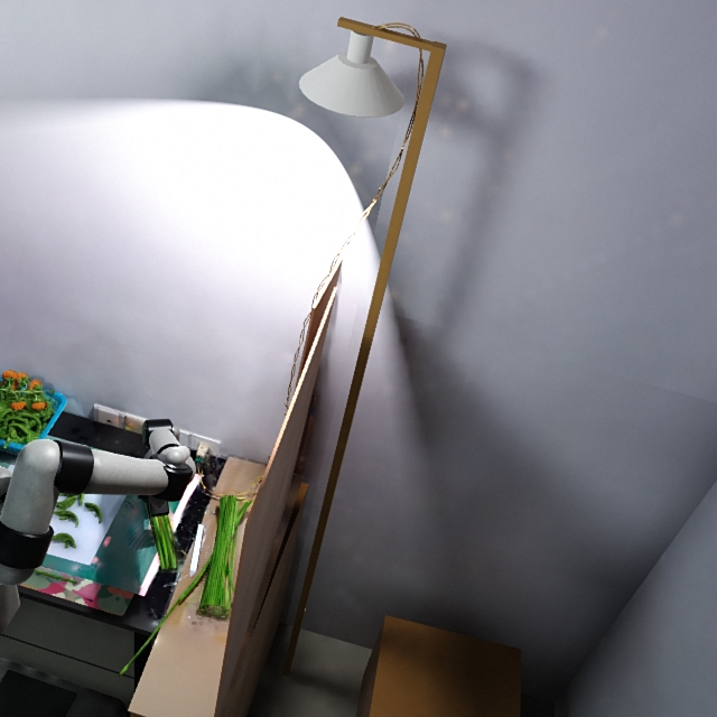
* **the green mat at (132, 538) range from camera:** 6.5 feet
* **direct distance the patterned cloth at (85, 588)–the green orange plant at (10, 387):** 1.9 feet
* **the wall socket panel at (115, 418) distance from viewpoint:** 7.2 feet
* **the green orange plant at (10, 387) depth (from camera):** 6.8 feet
* **depth of the patterned cloth at (85, 588):** 6.1 feet
* **est. distance the wall socket panel at (115, 418) to the green mat at (132, 538):** 1.2 feet
* **point-to-point distance the spot at pixel (155, 520)–the spot at pixel (233, 539):** 0.7 feet
* **the spot at pixel (155, 520) range from camera:** 6.6 feet
